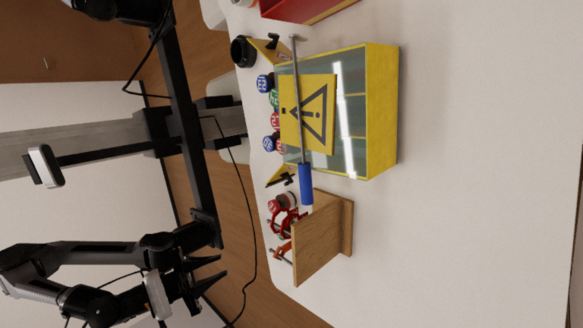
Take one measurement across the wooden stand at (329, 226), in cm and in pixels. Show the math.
True size ≈ 16.5 cm
Endpoints: (293, 276), (349, 199)
Size in pixels = sqrt((349 - 293)^2 + (276 - 199)^2) = 95 px
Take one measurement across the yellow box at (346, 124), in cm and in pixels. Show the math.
True size ≈ 16.3 cm
Endpoints: (345, 176), (348, 45)
Size in pixels = sqrt((348 - 345)^2 + (176 - 45)^2) = 131 px
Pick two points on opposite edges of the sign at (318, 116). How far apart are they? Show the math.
True size ≈ 10.6 cm
Endpoints: (318, 74), (318, 152)
Size in pixels = 152 - 74 = 78 px
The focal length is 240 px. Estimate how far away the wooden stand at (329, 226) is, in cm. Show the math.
Depth = focal length * true size / size in pixels = 240 * 16.5 / 95 = 41.7 cm
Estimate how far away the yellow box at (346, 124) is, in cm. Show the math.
Depth = focal length * true size / size in pixels = 240 * 16.3 / 131 = 29.9 cm
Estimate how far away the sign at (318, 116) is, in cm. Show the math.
Depth = focal length * true size / size in pixels = 240 * 10.6 / 78 = 32.6 cm
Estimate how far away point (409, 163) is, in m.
0.359
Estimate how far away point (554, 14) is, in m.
0.227
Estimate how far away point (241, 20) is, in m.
0.552
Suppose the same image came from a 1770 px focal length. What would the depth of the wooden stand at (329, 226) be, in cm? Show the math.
Depth = focal length * true size / size in pixels = 1770 * 16.5 / 95 = 307.4 cm
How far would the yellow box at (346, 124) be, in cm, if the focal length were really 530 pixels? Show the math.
Depth = focal length * true size / size in pixels = 530 * 16.3 / 131 = 65.9 cm
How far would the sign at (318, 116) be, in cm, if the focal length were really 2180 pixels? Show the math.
Depth = focal length * true size / size in pixels = 2180 * 10.6 / 78 = 296.3 cm
